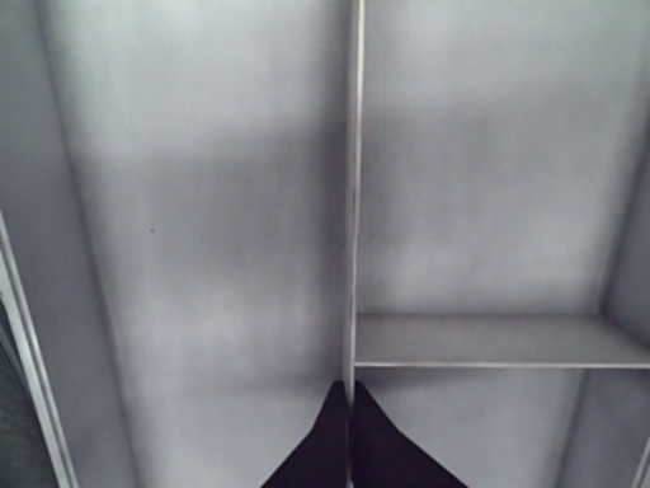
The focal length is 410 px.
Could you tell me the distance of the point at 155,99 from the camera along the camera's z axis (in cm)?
10.0

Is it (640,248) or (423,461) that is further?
(640,248)

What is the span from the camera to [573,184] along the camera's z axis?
0.107 metres

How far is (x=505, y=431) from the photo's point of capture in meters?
0.136

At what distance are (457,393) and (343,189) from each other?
75 millimetres

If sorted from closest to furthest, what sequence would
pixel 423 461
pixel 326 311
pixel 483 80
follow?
pixel 423 461
pixel 483 80
pixel 326 311

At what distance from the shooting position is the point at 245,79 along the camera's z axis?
0.323ft

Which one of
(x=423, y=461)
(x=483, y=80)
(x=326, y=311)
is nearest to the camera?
(x=423, y=461)

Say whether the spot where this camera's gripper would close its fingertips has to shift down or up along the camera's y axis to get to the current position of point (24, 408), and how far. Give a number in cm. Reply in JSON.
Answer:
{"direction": "down", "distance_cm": 33.4}

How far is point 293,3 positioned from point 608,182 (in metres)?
0.090

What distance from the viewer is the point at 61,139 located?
0.100m

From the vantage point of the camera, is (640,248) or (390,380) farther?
(390,380)

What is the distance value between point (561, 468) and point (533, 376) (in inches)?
1.54

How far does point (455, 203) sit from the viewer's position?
10.9cm

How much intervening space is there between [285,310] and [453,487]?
0.215ft

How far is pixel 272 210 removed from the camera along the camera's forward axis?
0.110m

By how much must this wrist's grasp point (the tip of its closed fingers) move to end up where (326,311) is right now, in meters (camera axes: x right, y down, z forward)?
(-0.006, -0.027, -0.005)

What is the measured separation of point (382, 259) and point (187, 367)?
0.226 ft

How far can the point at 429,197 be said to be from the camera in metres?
0.108

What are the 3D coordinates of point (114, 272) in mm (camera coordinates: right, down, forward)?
(-59, 8, 116)

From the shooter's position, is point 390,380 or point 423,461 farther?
point 390,380

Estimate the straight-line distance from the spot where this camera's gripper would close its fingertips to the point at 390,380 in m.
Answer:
0.015

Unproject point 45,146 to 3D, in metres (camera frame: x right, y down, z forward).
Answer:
(-0.065, -0.022, 0.095)

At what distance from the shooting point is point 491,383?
0.129m

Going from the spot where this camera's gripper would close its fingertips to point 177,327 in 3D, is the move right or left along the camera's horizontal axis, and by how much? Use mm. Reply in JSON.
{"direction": "left", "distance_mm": 50}

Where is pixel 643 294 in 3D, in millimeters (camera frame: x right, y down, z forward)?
(81, 13, 105)

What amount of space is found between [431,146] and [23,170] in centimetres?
9.4
